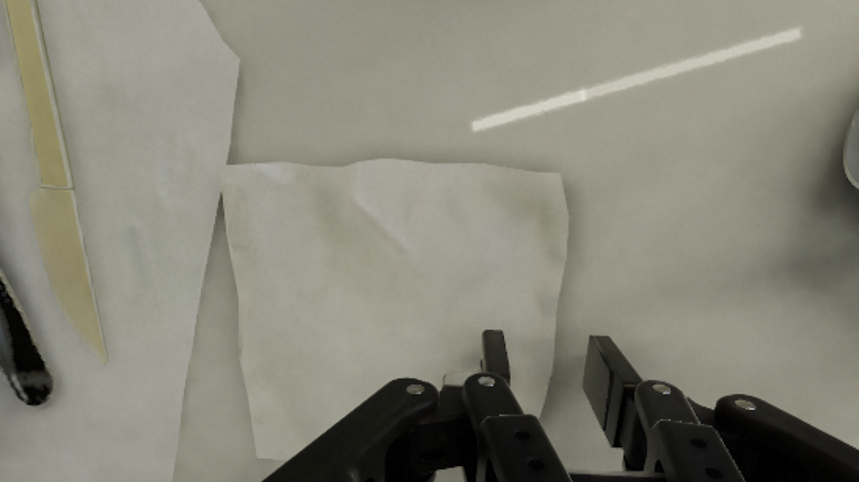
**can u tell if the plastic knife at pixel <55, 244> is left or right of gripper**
left

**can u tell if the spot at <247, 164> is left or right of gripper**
left

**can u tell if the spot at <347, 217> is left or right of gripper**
left

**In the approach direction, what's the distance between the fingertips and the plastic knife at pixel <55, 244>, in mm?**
13

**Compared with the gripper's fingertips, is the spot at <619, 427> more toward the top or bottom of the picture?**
Bottom.

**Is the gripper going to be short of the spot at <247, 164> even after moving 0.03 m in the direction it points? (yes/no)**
No.

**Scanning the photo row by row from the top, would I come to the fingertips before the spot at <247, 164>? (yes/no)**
No.

